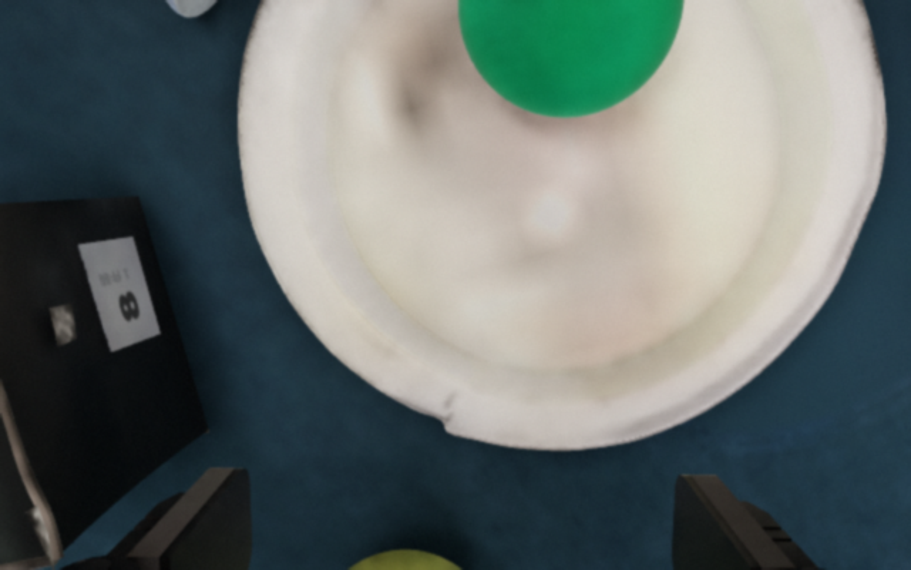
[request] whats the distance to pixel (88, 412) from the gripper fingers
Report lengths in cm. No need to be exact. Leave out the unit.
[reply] 11
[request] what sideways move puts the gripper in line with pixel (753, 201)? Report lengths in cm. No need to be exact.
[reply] right by 10
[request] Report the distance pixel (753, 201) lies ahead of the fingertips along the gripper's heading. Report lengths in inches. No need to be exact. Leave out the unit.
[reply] 4
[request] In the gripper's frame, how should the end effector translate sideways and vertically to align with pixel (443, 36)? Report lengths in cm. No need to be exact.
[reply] left by 1 / up by 12
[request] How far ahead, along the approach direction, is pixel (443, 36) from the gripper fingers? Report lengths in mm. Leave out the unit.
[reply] 103
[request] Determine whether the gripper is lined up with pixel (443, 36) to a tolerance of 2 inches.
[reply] No.
